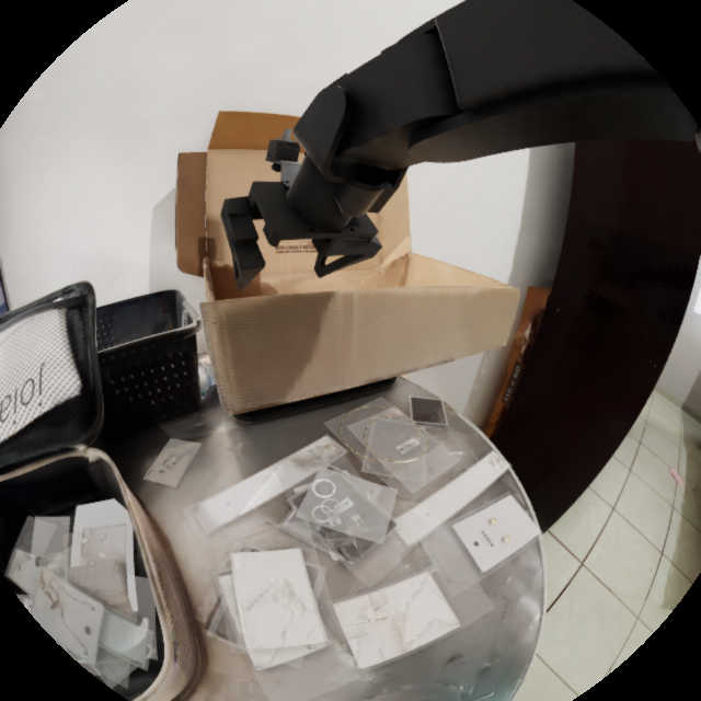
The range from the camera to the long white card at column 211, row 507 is 21.1 centimeters.
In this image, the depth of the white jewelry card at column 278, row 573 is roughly 16.4 centimeters.
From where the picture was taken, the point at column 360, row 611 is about 14.7 centimeters away.
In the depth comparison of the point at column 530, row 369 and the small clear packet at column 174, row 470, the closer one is the small clear packet at column 174, row 470.
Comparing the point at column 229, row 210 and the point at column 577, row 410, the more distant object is the point at column 577, row 410.
